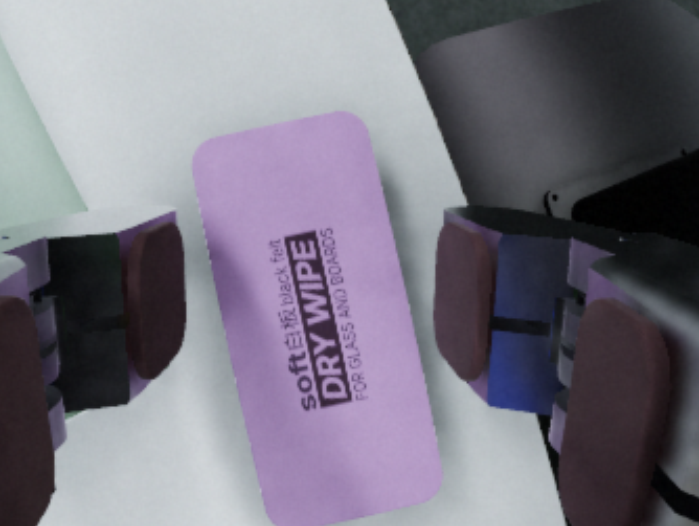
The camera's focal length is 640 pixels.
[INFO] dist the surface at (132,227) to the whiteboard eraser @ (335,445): 8.0 centimeters
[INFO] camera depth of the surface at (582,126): 59.5 centimeters
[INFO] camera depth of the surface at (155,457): 18.7 centimeters
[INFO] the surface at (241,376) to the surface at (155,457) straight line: 5.3 centimeters
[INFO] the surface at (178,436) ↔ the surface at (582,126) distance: 53.0 centimeters
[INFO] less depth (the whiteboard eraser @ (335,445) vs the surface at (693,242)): The whiteboard eraser @ (335,445)
